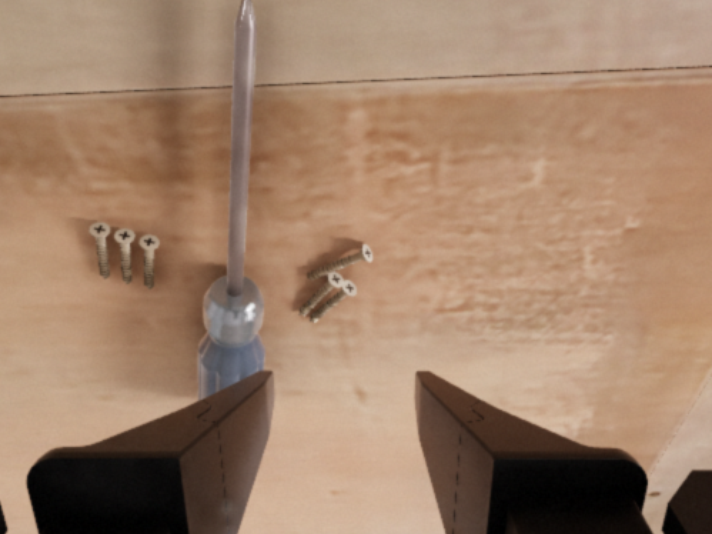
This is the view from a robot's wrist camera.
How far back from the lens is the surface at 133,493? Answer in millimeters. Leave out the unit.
117

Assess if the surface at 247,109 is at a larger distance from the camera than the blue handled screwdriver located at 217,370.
No.

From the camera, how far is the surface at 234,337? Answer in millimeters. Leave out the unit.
234

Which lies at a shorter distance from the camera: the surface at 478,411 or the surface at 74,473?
surface at 74,473

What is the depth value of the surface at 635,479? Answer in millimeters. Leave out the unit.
116

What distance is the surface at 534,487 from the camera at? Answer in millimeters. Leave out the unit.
116

